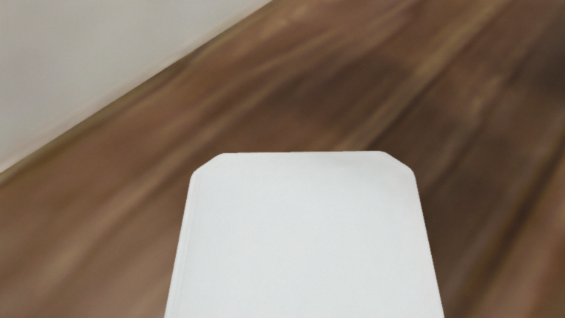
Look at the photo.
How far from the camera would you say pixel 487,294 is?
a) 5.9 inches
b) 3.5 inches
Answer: a
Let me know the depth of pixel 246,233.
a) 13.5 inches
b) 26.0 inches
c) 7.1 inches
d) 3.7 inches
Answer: d
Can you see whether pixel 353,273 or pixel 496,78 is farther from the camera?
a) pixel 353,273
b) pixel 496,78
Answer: b
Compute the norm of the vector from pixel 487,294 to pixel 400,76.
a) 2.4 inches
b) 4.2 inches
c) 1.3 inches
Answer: b
